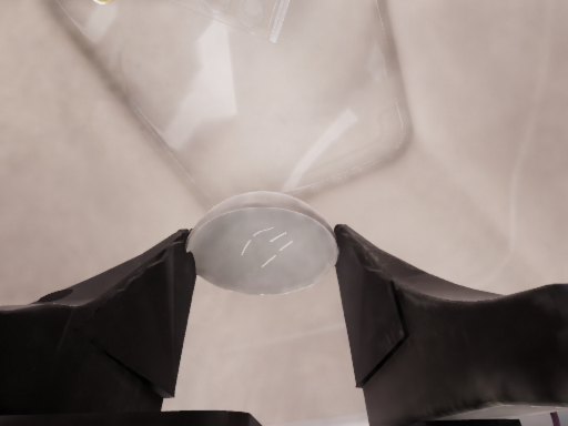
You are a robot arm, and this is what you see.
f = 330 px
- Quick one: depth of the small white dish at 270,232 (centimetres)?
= 16.1
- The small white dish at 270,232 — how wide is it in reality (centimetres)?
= 6.2
